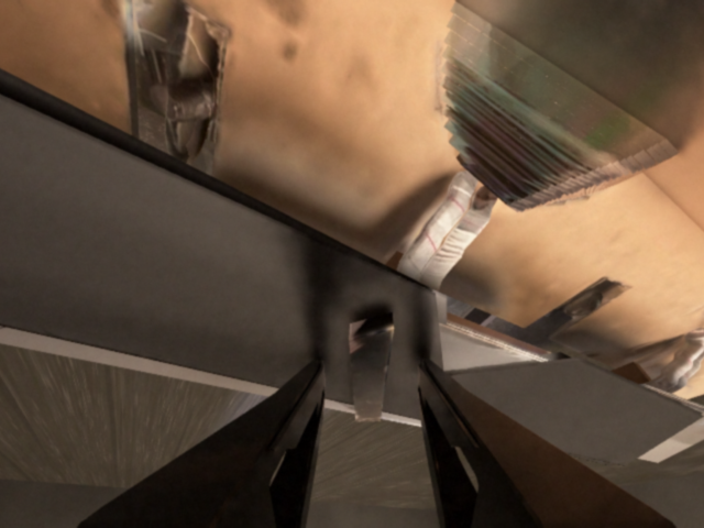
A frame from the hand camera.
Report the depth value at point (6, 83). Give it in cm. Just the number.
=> 5.5
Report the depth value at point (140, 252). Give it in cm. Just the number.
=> 7.7
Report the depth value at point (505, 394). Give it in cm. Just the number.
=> 13.1
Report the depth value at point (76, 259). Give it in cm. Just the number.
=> 8.0
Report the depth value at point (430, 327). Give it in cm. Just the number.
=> 9.5
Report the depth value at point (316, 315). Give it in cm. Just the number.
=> 9.3
